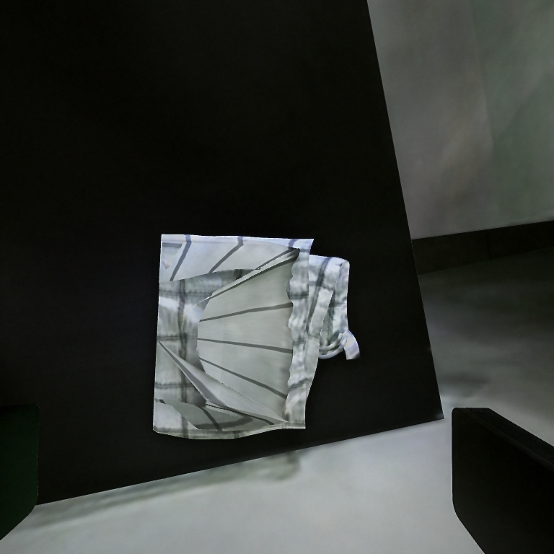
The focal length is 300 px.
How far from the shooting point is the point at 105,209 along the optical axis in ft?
0.731

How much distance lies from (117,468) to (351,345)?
20.5 cm

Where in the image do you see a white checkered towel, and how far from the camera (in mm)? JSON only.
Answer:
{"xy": [278, 316], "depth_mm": 221}

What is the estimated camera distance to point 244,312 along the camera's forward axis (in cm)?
21.9

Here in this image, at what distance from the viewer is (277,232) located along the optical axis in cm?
22.6

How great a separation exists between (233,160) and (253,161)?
15 millimetres

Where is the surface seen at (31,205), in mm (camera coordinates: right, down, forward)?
(-180, -53, 222)

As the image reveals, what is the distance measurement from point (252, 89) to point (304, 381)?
0.217 m

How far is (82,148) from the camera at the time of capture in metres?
0.220

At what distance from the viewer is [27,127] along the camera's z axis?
0.716ft

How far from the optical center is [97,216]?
223mm

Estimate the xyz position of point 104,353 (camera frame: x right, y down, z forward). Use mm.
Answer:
(-130, 58, 229)

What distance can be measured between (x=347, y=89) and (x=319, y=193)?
0.254 ft

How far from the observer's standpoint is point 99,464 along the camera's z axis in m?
0.235

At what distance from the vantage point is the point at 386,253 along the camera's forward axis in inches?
8.98
